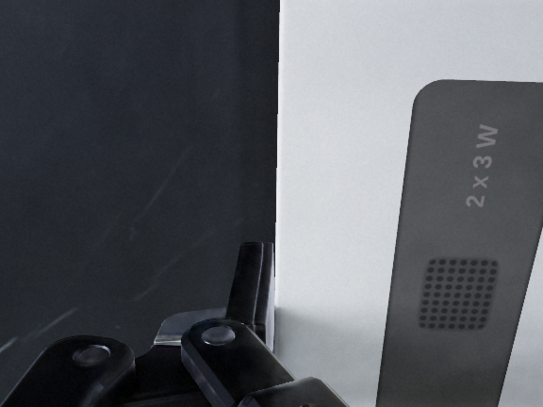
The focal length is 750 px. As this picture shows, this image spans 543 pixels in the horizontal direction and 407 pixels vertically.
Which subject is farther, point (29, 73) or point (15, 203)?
point (15, 203)

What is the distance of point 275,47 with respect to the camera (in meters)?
0.19

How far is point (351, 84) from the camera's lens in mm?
111

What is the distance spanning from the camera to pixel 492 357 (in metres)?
0.14

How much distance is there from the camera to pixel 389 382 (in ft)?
0.47

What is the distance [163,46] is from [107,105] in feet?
0.08

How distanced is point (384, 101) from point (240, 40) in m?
0.09

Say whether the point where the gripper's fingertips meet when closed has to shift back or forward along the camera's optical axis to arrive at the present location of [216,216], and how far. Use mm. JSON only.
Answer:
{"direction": "forward", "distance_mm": 49}

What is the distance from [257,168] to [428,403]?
8.7 cm

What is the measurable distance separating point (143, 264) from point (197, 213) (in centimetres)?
2.5

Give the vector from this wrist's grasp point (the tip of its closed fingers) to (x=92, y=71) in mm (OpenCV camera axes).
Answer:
(-80, -51, 26)

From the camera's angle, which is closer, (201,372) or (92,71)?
(201,372)

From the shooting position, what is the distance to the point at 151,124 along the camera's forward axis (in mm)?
203

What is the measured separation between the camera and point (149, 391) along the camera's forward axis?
114mm

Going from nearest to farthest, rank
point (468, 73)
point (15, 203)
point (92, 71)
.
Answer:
point (468, 73)
point (92, 71)
point (15, 203)

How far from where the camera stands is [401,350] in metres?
0.14

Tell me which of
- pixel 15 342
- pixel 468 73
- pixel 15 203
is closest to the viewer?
pixel 468 73

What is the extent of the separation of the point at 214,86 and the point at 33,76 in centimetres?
4.7

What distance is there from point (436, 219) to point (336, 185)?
1.8 centimetres

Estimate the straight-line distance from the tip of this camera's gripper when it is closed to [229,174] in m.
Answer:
0.07

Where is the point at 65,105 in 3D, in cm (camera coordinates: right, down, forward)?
(-5.5, -2.6, 20.1)

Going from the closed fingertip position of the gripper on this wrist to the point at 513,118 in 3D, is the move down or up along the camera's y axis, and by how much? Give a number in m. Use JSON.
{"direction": "up", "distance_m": 0.029}

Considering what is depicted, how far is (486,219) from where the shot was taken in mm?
123

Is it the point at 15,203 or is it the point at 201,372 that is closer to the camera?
the point at 201,372

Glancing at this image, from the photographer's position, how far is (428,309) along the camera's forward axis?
134 millimetres

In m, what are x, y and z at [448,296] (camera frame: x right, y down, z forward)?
(0.031, 0.016, 0.132)

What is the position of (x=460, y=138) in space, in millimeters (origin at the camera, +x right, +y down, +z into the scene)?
(29, -10, 115)
